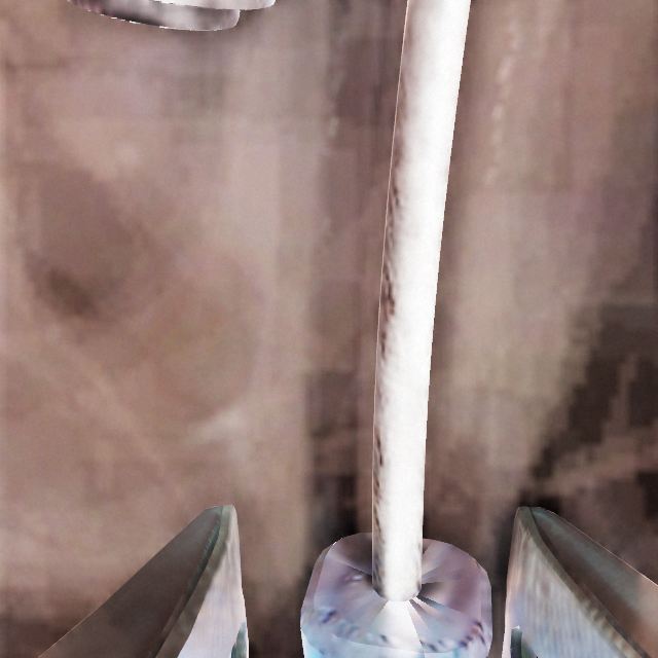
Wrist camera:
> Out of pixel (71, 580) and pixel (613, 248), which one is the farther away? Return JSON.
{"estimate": "pixel (71, 580)"}
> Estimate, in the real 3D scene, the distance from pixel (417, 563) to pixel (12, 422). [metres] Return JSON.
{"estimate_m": 0.050}
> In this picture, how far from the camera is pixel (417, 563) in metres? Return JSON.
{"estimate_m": 0.072}
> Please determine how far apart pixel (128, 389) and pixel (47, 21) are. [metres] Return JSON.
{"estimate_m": 0.038}
